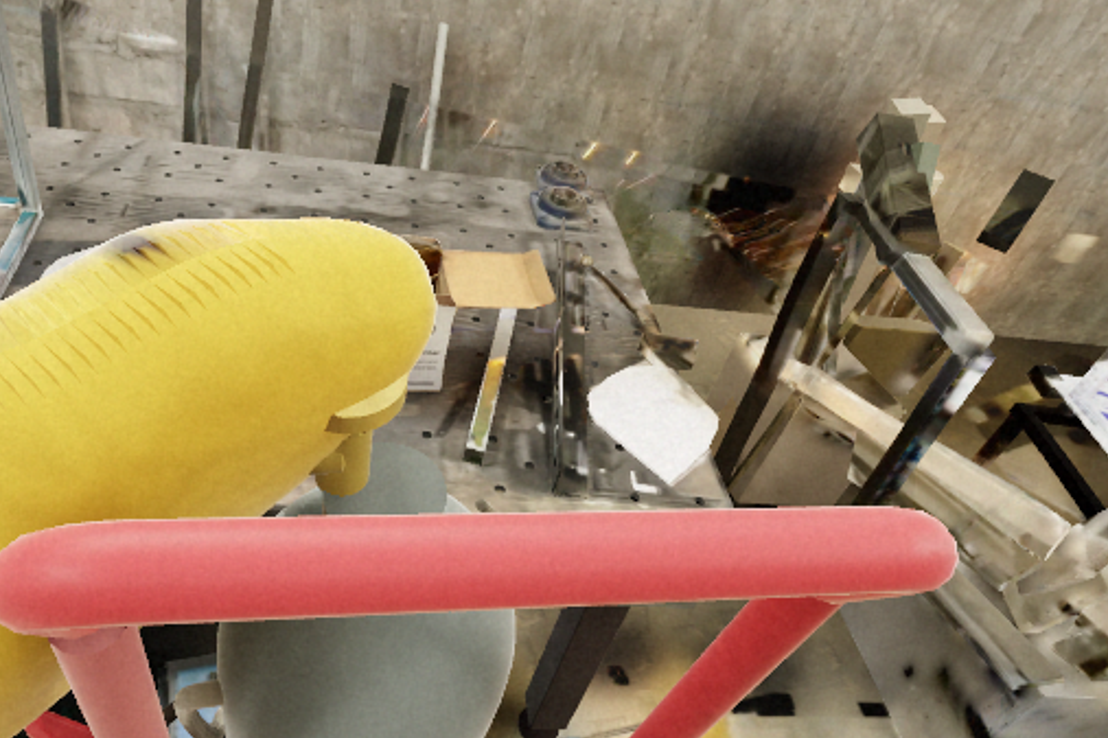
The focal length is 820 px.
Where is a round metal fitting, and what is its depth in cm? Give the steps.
Position in the image: (548, 202)
Opposite edges: (529, 209), (586, 209)
Span in the image = 586 - 529 = 57 px
Physical span ~ 11.9 cm
Depth = focal length * physical span / span in the image = 820 * 11.9 / 57 = 171.2 cm
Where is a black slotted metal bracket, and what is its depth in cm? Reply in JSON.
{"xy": [570, 478], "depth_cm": 119.4}
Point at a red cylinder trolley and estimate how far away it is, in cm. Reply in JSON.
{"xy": [110, 675], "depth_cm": 32.8}
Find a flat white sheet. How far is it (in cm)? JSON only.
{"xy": [655, 421], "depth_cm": 131.4}
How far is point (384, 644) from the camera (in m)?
0.46
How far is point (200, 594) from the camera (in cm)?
24.2
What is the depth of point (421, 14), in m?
2.34
